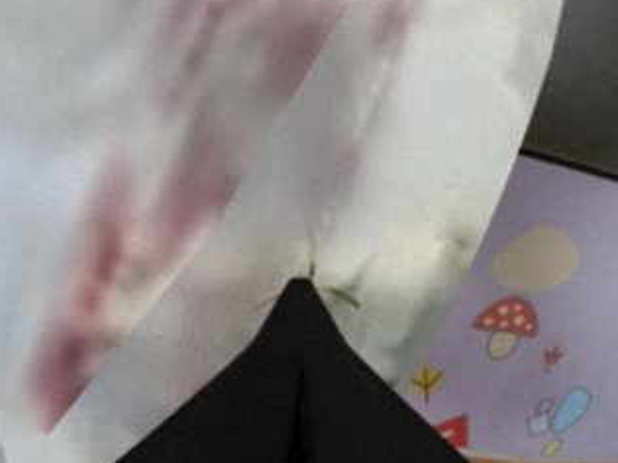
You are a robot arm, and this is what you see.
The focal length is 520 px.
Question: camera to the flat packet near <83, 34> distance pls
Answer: Roughly 9.7 cm

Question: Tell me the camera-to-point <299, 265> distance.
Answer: Roughly 11.6 cm

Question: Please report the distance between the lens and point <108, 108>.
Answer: Roughly 10.1 cm

